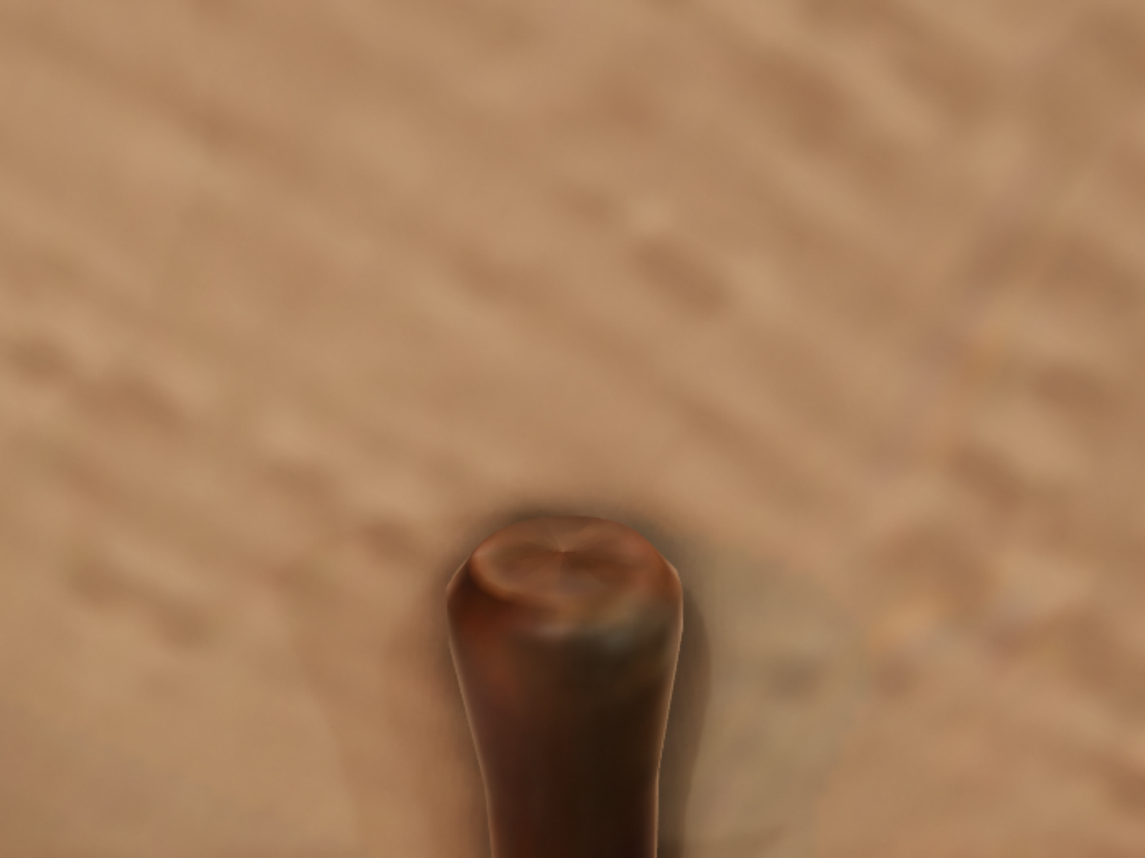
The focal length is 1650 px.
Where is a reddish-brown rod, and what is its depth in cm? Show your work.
Pixel: (567, 773)
Edge pixels: (468, 719), (666, 719)
Size in the image = 666 − 468 = 198 px
Real size ≈ 1.2 cm
Distance from the camera = focal length × real size ÷ size in the image = 1650 × 1.2 ÷ 198 = 10.0 cm
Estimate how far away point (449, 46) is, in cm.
9.5
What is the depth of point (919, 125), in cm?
9.6
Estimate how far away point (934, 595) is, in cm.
10.8
